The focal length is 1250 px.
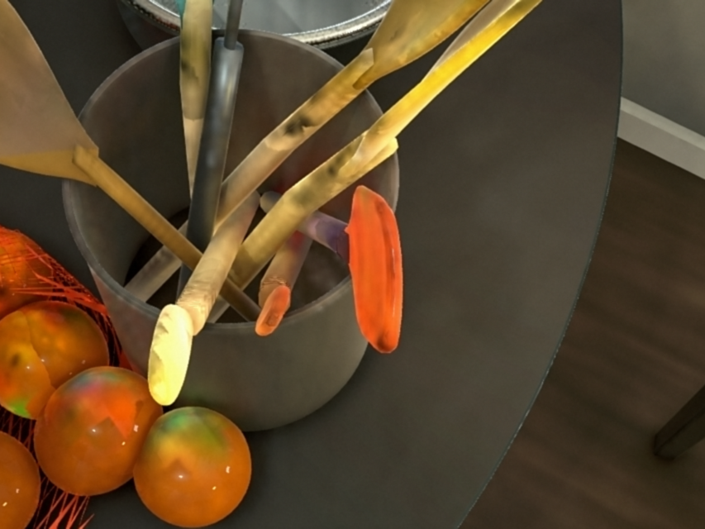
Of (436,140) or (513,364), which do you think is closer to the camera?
(513,364)

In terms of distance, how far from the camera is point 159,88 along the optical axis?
54.0 cm

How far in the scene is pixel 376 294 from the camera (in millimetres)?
431

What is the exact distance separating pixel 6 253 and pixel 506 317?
25.1 centimetres

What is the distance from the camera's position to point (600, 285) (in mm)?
1444

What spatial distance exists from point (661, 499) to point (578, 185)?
770 millimetres

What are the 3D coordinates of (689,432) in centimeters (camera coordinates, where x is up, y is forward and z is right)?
(-17.0, 126.7, 34.0)

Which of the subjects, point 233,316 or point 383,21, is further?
point 233,316

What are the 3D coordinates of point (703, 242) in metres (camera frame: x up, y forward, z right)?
(0.026, 1.470, 0.411)

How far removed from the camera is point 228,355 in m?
0.501

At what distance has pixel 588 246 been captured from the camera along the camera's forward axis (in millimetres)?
663

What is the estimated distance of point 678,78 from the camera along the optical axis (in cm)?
138.5

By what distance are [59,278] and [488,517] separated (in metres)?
0.800

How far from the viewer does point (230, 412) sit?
583 millimetres

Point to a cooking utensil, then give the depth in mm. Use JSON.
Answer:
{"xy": [405, 32], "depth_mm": 474}

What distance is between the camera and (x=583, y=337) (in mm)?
1420

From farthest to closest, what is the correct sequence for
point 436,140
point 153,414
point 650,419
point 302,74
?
point 650,419 → point 436,140 → point 153,414 → point 302,74

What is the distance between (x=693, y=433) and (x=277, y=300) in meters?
0.924
